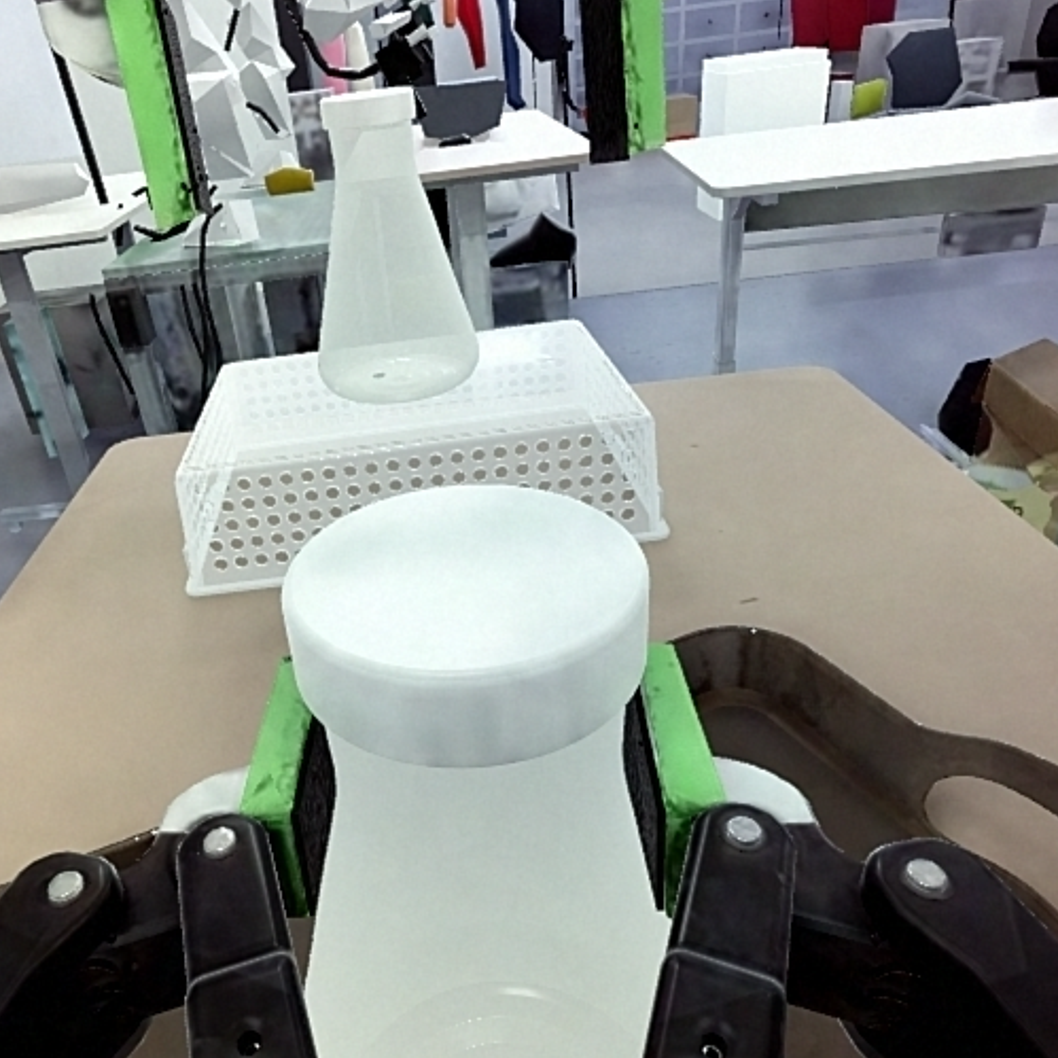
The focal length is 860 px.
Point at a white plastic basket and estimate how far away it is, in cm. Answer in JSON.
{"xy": [295, 420], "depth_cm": 53.1}
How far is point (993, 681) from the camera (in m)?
0.375
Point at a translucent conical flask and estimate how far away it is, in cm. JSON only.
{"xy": [380, 353], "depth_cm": 50.7}
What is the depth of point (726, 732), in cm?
36.2
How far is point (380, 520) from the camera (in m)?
0.138
